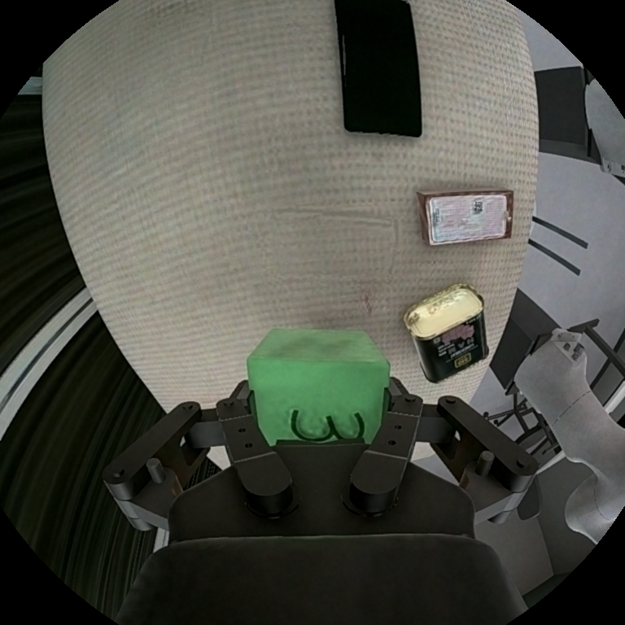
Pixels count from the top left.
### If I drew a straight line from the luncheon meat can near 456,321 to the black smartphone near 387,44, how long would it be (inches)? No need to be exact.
Close to 11 in.

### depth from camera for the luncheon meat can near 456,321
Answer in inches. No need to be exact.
The camera is 10 in from the luncheon meat can near 456,321.

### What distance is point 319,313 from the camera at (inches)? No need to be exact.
The depth is 12 in.

